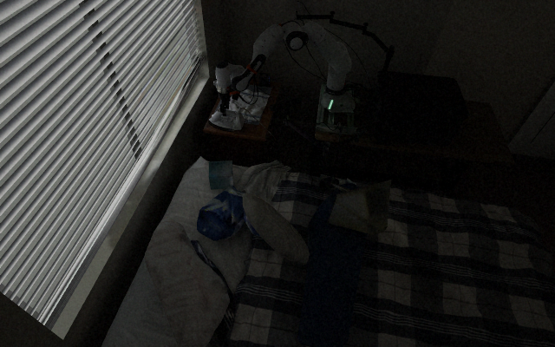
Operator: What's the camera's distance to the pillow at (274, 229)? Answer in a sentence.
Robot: From the viewpoint of this photo, the pillow at (274, 229) is 1.45m away.
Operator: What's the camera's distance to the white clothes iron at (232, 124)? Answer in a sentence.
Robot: From the viewpoint of this photo, the white clothes iron at (232, 124) is 2.33m away.
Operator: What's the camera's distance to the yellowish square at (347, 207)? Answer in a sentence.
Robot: From the viewpoint of this photo, the yellowish square at (347, 207) is 1.60m away.
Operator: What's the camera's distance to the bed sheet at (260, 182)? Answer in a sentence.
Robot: From the viewpoint of this photo, the bed sheet at (260, 182) is 2.00m away.
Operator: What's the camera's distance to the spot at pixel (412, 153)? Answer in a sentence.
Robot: From the viewpoint of this photo, the spot at pixel (412, 153) is 3.18m away.
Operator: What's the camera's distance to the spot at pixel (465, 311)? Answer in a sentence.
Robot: From the viewpoint of this photo, the spot at pixel (465, 311) is 1.58m away.
